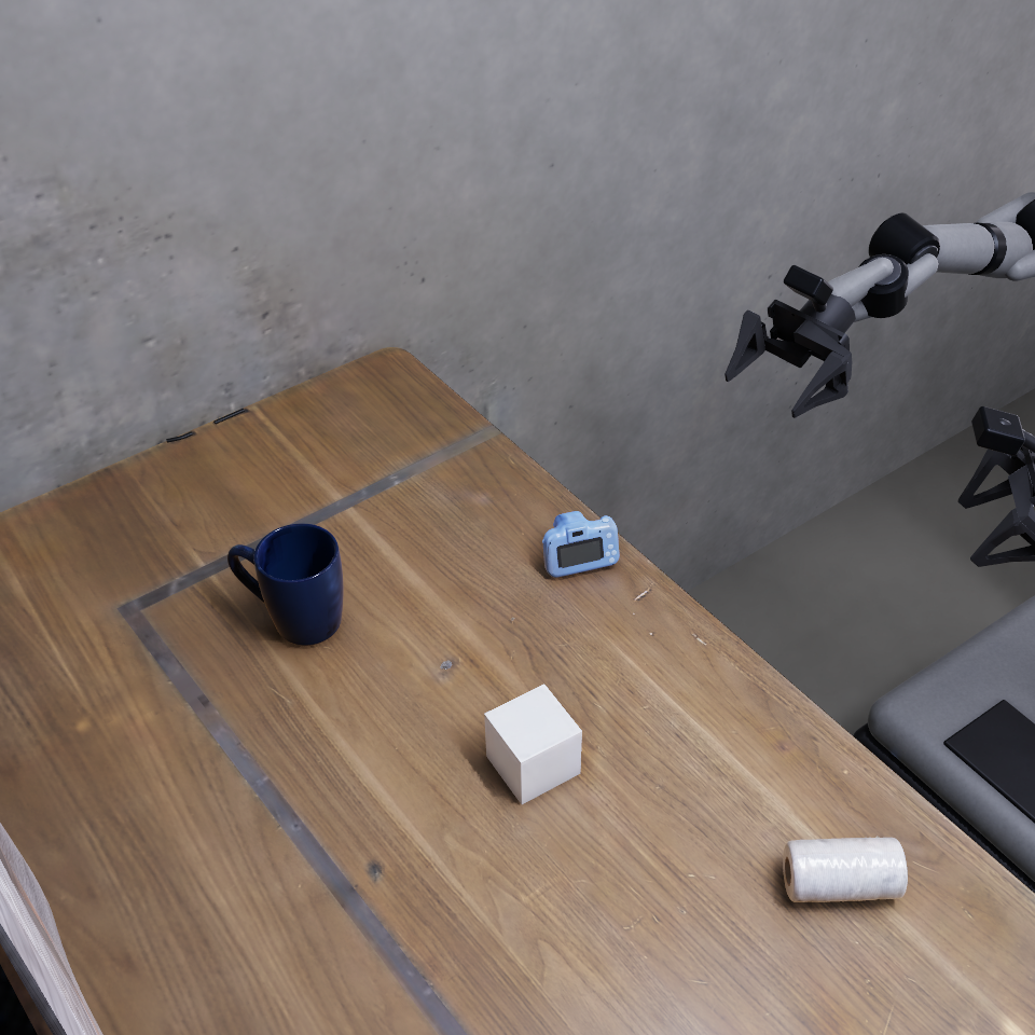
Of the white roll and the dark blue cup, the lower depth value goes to the white roll.
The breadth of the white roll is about 5cm.
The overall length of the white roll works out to 10cm.
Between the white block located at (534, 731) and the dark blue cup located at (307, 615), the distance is 27cm.
